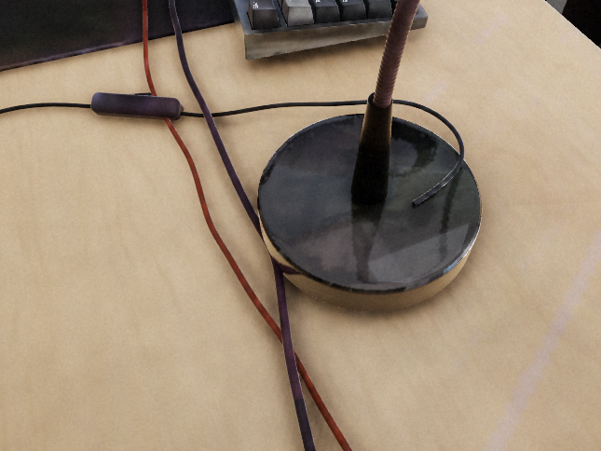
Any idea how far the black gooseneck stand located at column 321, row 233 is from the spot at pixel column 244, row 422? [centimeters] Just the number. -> 9.4
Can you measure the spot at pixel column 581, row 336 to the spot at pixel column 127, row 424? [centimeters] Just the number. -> 21.6
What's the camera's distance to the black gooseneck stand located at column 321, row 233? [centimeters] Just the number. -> 26.7
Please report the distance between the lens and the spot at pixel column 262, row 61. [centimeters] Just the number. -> 37.6
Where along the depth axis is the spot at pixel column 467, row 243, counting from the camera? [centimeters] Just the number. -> 26.1
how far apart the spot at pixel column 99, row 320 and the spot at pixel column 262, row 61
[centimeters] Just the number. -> 20.8
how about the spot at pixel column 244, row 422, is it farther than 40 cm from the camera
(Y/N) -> N
